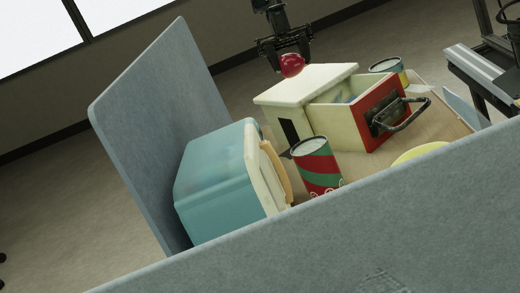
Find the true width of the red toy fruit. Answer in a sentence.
The red toy fruit measures 4.3 centimetres across.
